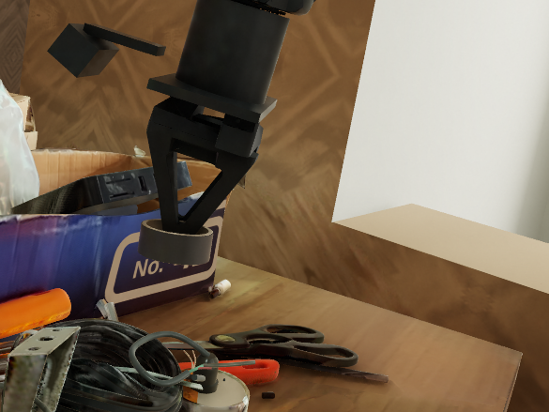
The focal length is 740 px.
Of point (122, 358) and point (14, 127), which is a longer way from the camera? Answer: point (14, 127)
Find the depth of the black scissors seen at (261, 345). Roughly is fine. Answer: around 24 inches
How far from the camera would you say point (200, 296) is? Roughly is fine. Answer: around 29 inches
